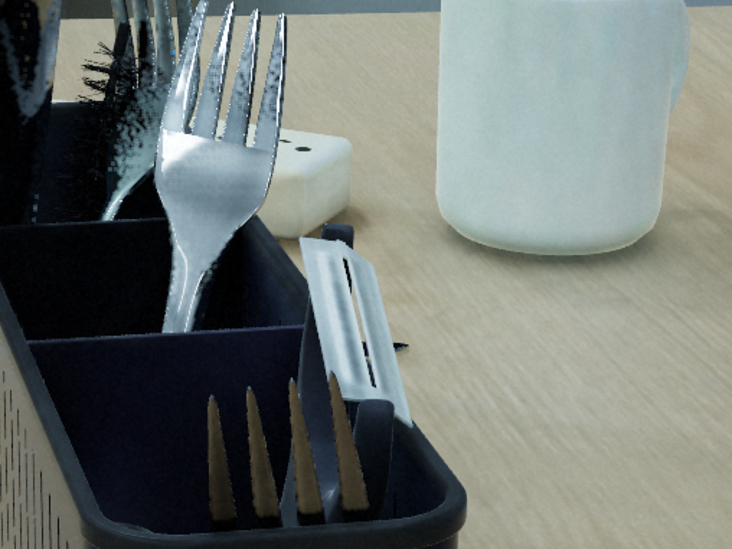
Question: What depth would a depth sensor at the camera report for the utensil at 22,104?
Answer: The depth of the utensil at 22,104 is 0.538 m.

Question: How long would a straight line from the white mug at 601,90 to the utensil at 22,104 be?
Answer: The real-world distance between the white mug at 601,90 and the utensil at 22,104 is approximately 0.398 m.

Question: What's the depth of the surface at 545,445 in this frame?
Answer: The distance from the camera to the surface at 545,445 is 0.771 m.

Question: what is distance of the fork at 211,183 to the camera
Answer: In this image, the depth of the fork at 211,183 is roughly 0.577 m.

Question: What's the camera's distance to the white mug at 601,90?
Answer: Seen from the camera, the white mug at 601,90 lies at a depth of 0.909 m.

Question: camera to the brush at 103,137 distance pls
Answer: In this image, the depth of the brush at 103,137 is roughly 0.660 m.

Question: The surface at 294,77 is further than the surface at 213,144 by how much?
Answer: Seen from the camera, the surface at 294,77 lies further off than the surface at 213,144 by about 0.570 m.

